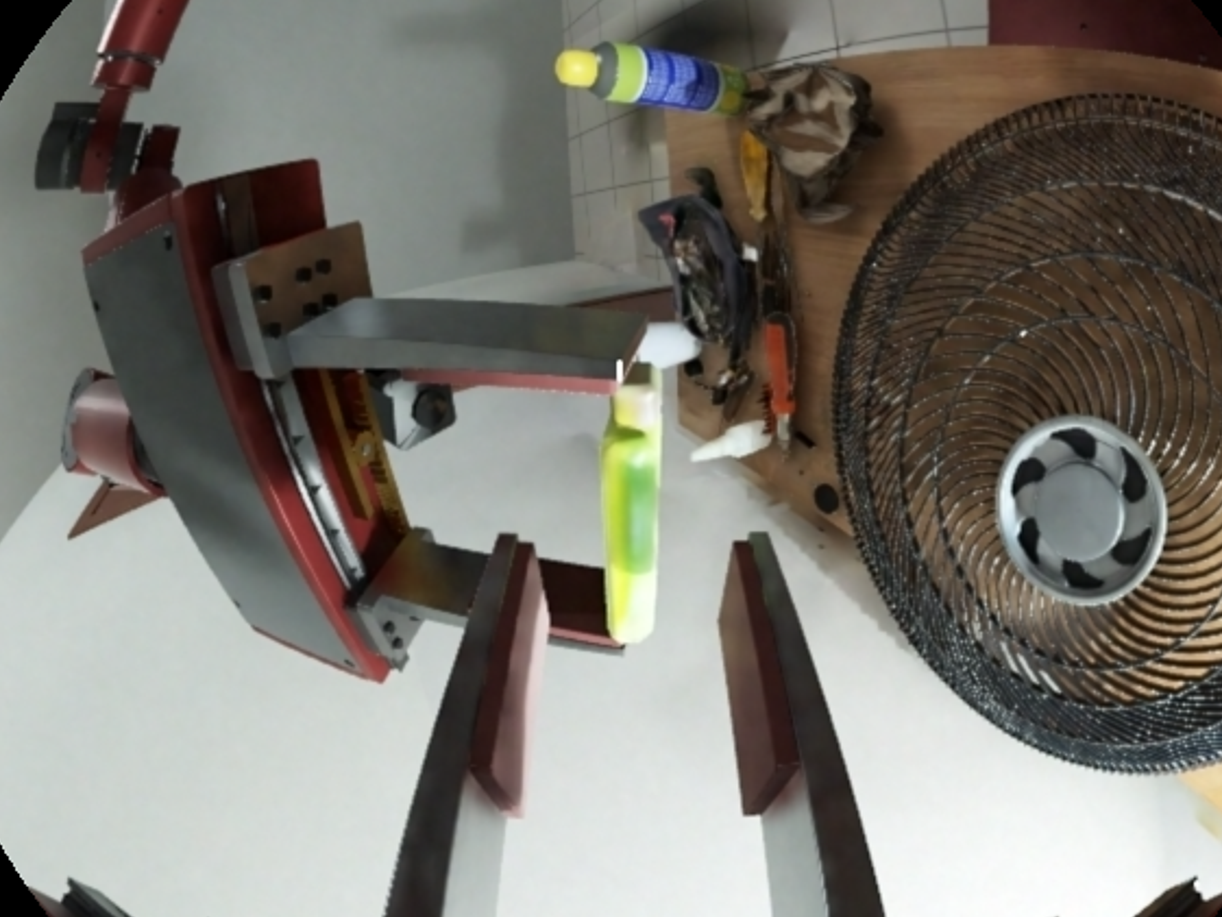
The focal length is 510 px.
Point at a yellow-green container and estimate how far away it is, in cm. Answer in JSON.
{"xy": [630, 499], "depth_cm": 9.1}
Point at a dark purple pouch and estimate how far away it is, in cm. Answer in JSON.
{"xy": [737, 286], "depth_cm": 57.1}
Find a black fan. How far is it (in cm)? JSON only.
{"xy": [1101, 530], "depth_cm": 20.8}
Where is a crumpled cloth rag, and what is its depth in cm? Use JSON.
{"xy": [807, 127], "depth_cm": 33.2}
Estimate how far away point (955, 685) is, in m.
0.374
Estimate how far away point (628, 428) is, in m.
0.089
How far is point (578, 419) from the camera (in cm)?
97.7
